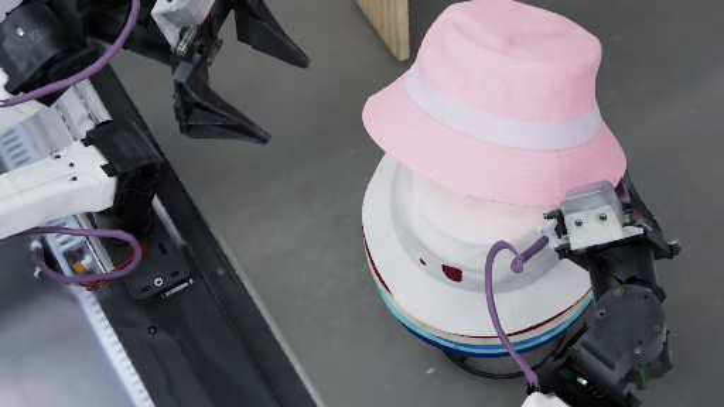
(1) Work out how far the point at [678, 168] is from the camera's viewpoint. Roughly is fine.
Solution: 2.0 meters
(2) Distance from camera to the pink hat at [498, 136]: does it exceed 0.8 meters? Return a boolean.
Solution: true
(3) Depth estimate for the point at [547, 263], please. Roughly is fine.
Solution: 1.6 meters
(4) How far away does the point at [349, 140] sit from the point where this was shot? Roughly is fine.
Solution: 2.0 meters
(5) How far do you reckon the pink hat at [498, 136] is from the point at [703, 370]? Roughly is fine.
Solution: 0.5 meters
